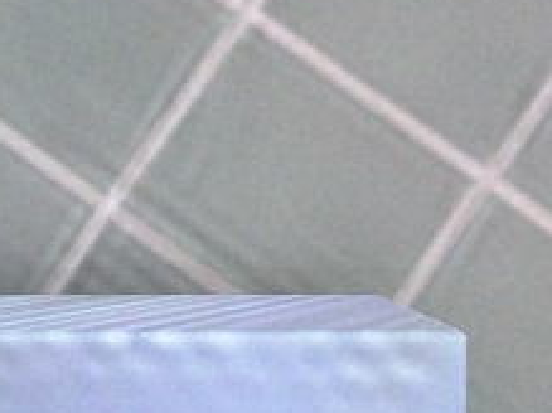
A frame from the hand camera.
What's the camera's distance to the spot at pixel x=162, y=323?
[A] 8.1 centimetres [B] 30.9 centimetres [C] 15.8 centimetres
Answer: [C]
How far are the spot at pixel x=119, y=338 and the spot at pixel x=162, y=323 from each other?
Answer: 1.1 centimetres.
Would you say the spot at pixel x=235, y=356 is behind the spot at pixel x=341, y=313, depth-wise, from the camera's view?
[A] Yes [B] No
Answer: [B]
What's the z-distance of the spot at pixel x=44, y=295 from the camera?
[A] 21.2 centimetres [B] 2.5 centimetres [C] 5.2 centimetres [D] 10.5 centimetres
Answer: [A]
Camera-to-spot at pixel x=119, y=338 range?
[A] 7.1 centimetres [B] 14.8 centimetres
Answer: [B]
